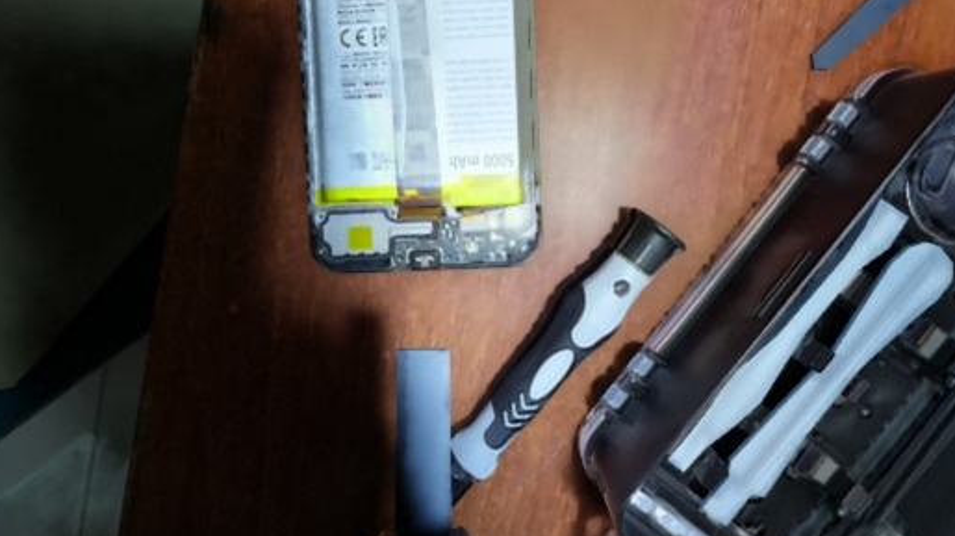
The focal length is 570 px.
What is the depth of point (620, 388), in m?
0.167
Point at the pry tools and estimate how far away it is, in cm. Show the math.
Pixel: (764, 446)
Edges: (708, 513), (941, 248)
Span in the image = √((941 − 708)² + (513 − 248)²) = 353 px
Actual span ≈ 9.0 cm
Depth = focal length × actual span / span in the image = 570 × 9.0 / 353 = 14.5 cm
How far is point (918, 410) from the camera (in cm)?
15.9
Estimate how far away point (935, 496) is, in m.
0.160
